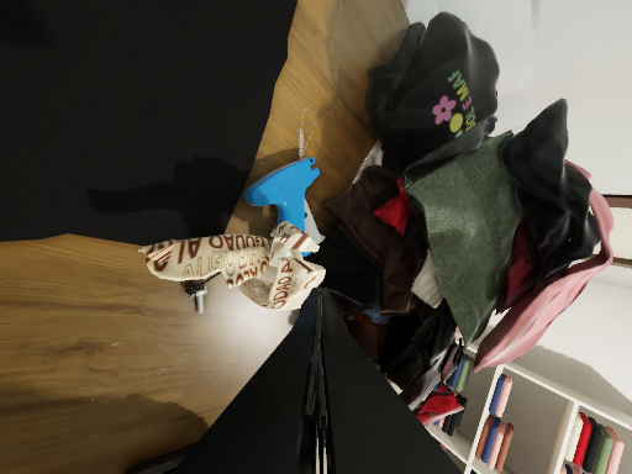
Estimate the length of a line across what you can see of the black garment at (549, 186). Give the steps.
Physical size ≈ 18.1 cm
Edge pixels: (535, 117), (566, 268)
Apparent size = √((566 - 535)² + (268 - 117)²) = 154 px
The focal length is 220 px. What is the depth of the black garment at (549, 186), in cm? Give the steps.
Distance = focal length · physical size / apparent size = 220 · 18.1 / 154 = 25.9 cm
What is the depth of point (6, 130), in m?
0.14
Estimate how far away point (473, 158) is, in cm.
27.7
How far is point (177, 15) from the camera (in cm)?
18.4
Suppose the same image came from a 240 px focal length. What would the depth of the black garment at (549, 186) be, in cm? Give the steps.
Distance = focal length · physical size / apparent size = 240 · 18.1 / 154 = 28.2 cm
